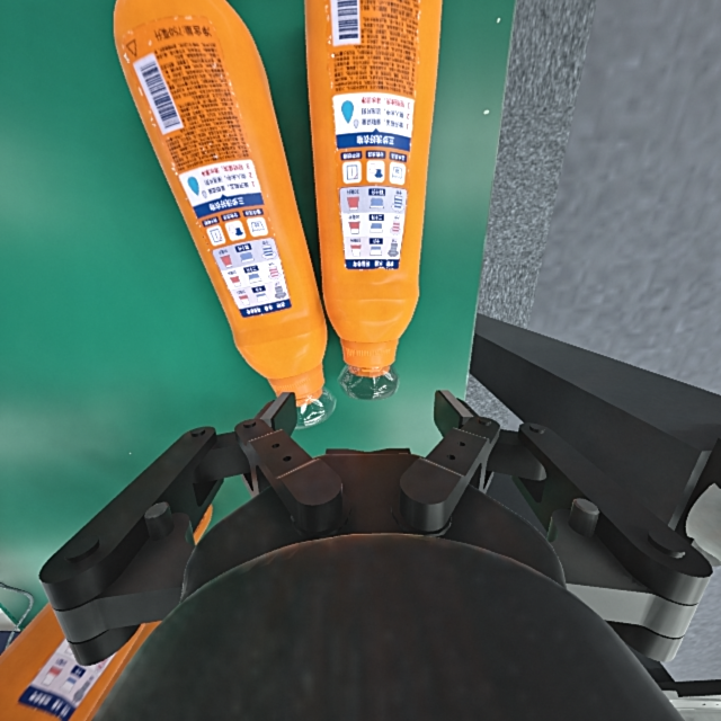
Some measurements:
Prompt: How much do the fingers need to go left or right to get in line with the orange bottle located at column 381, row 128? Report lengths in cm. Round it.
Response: right 1

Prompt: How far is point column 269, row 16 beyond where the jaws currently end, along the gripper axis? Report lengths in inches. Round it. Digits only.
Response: 4

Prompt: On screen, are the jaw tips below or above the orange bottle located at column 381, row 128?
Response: Below.

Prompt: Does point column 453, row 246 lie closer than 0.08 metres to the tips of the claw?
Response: No.

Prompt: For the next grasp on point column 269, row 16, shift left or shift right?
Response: left

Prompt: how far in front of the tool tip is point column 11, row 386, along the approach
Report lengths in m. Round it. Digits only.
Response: 0.13

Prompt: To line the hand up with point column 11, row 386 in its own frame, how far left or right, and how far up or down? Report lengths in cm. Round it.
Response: left 42, then down 4

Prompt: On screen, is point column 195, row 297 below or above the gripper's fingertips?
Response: Above.

